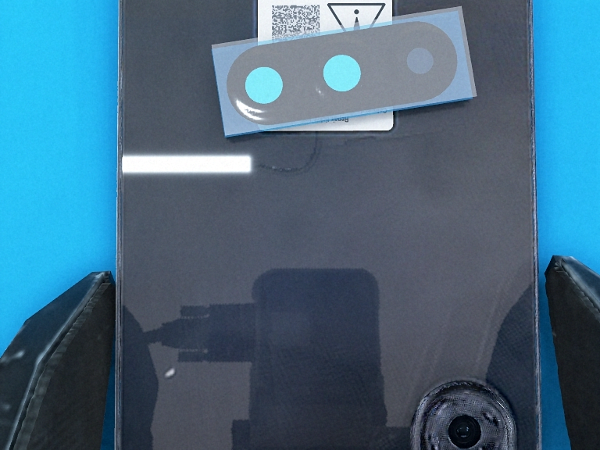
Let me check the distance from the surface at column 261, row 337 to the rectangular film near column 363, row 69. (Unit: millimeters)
Approx. 51 millimeters.
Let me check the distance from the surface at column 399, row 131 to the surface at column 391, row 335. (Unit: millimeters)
Approx. 37 millimeters.
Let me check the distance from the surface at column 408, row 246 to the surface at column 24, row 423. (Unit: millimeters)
Approx. 67 millimeters.
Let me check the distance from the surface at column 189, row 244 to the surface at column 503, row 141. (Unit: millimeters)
Approx. 60 millimeters.
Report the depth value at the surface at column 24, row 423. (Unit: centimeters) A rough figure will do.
Approx. 8 centimeters.
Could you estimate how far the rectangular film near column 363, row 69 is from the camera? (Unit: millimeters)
Approx. 104 millimeters.
